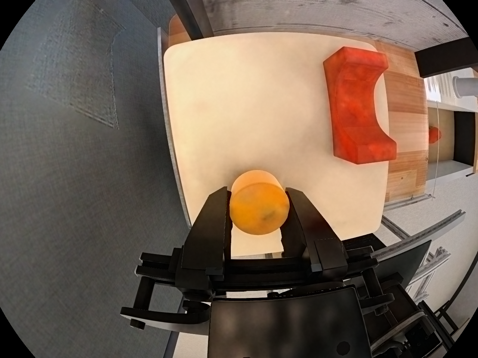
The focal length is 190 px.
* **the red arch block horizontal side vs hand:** Right
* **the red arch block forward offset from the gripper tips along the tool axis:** 21 millimetres
